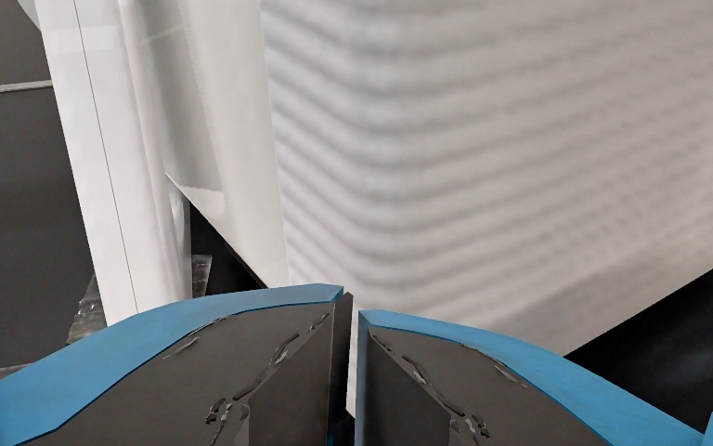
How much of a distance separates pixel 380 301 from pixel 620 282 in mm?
81

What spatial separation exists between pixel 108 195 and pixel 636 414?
6.18 inches

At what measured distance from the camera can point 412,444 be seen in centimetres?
7.6

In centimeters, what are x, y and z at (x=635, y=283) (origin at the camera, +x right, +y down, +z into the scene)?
(7.9, 1.7, 20.1)

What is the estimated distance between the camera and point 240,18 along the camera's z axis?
0.168m

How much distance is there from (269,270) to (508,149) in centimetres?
9.5

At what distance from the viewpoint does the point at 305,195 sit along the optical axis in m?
0.155

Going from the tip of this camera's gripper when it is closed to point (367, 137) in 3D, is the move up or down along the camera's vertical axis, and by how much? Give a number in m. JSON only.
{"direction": "up", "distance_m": 0.041}

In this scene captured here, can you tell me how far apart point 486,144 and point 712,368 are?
0.557 ft

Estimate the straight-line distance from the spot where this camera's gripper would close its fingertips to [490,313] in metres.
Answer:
0.073

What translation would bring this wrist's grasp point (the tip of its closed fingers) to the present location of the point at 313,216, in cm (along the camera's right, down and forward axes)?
(-0.8, -2.7, 5.4)

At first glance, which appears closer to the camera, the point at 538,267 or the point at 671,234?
the point at 538,267

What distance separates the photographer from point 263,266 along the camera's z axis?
0.214 metres

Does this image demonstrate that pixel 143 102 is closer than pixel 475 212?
No

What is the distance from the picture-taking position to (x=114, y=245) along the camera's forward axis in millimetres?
197

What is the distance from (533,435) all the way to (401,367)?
0.020 meters

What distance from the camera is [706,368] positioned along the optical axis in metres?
0.254

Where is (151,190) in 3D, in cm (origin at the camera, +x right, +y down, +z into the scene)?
(-5.6, -0.9, 19.5)

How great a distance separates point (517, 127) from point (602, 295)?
76 millimetres

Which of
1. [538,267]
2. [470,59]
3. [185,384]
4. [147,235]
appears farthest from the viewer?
[147,235]

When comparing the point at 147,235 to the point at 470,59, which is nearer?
the point at 470,59

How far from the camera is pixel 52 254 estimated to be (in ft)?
1.027

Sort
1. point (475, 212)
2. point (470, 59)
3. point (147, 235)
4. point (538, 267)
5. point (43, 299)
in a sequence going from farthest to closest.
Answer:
point (43, 299), point (147, 235), point (538, 267), point (475, 212), point (470, 59)

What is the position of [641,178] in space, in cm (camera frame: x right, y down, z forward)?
(6.9, -1.1, 17.3)

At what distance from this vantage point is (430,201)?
138mm

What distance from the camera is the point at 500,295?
0.165m

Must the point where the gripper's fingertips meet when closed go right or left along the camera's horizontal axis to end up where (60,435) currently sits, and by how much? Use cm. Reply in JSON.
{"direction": "left", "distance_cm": 2.1}
